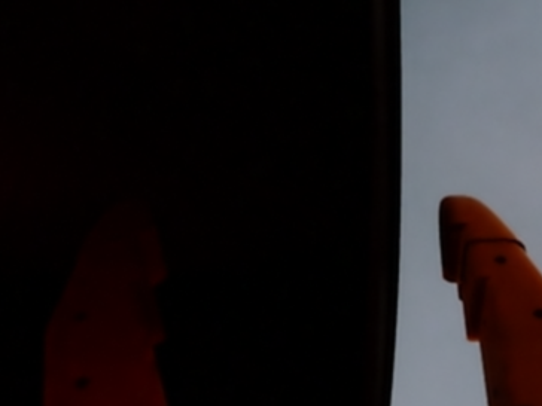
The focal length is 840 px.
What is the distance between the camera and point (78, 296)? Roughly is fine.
4 in
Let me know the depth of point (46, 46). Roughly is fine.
6 in
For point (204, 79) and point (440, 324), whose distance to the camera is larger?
point (440, 324)
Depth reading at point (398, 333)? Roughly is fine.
8 in
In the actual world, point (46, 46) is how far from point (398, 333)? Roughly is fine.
4 in
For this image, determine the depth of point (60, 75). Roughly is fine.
6 in
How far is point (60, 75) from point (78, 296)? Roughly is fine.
2 in
